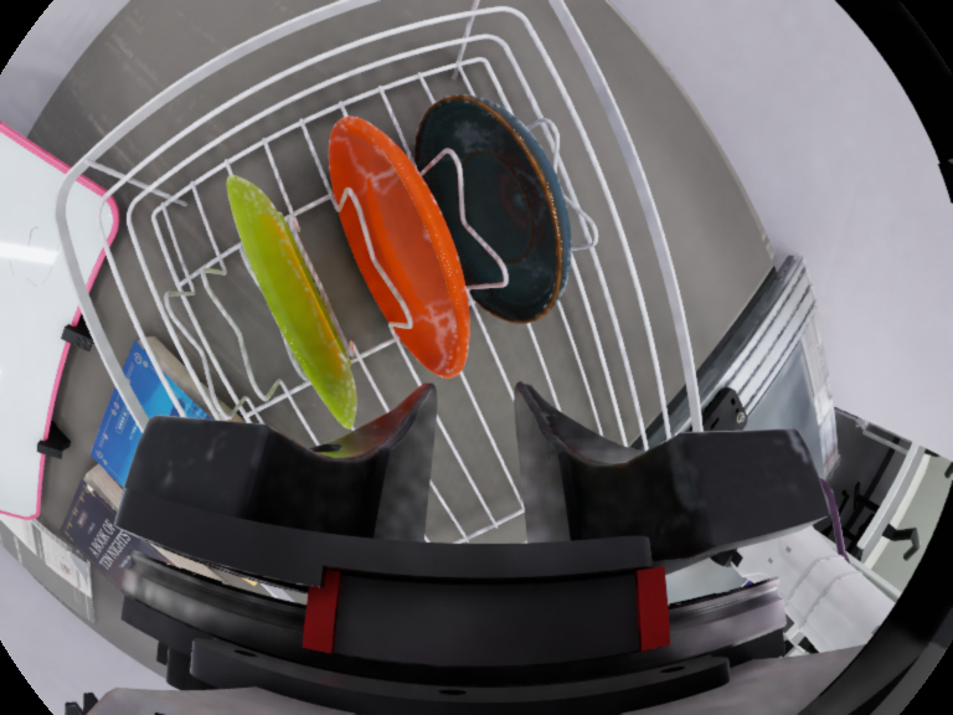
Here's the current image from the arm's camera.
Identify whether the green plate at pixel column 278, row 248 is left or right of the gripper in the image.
Left
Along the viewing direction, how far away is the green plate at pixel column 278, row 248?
13.0 cm
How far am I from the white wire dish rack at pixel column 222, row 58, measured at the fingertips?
19.8 cm
